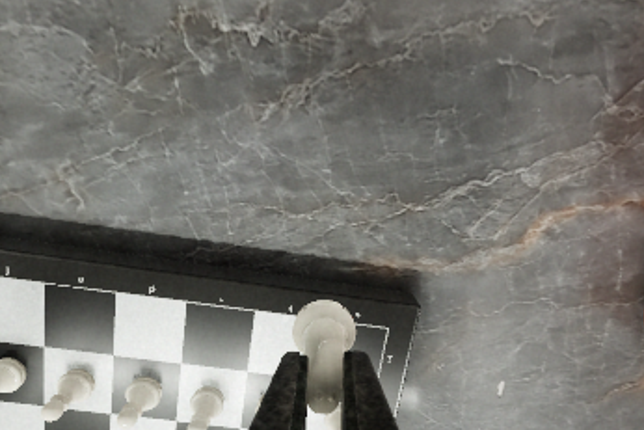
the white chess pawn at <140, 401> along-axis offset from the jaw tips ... 4.2 cm
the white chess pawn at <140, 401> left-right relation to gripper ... left
